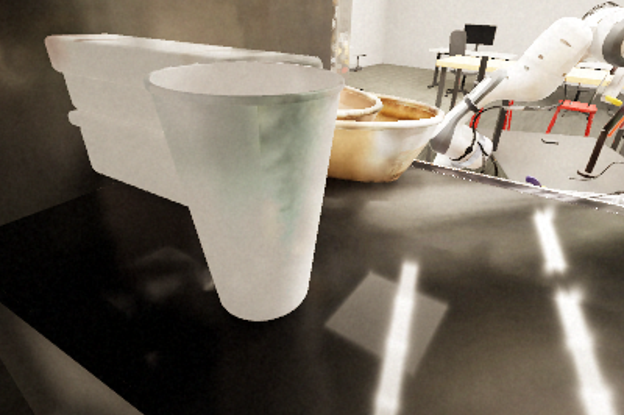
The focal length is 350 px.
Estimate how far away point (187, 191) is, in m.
0.157
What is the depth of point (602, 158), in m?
1.526
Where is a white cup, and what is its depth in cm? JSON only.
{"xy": [273, 141], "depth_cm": 13.6}
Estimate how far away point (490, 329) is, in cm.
19.9
